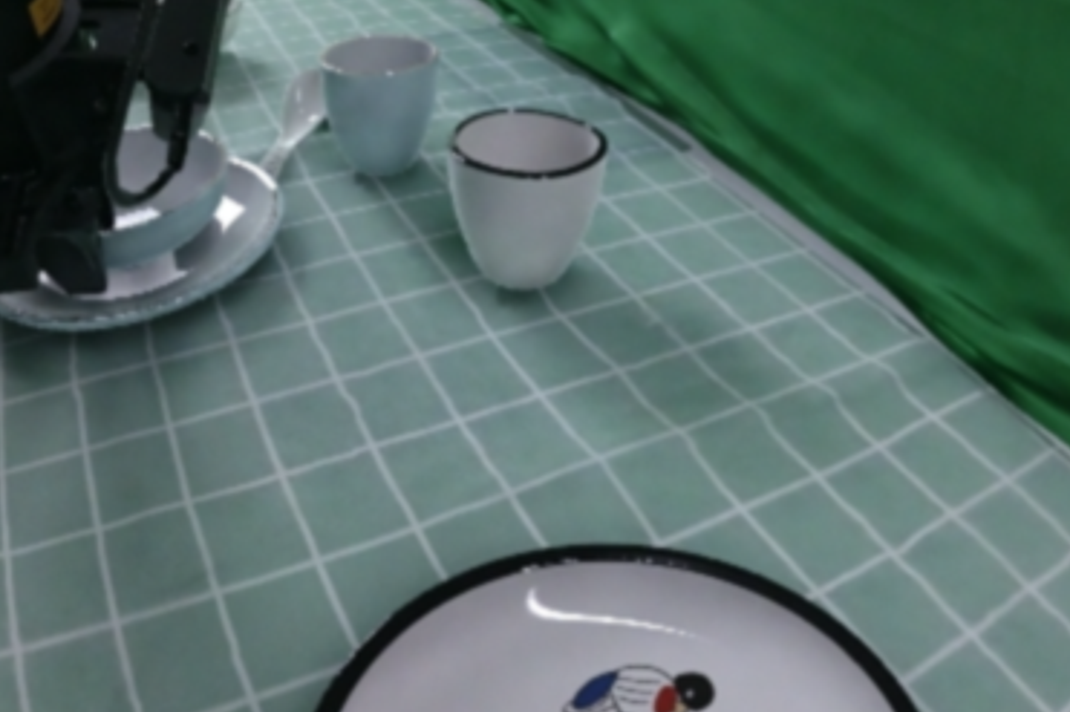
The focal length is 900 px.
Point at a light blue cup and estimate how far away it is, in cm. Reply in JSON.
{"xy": [382, 93], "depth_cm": 48.7}
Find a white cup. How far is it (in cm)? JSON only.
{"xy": [537, 185], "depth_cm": 39.3}
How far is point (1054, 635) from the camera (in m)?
0.294
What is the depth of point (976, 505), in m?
0.348
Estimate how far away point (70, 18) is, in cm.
28.6
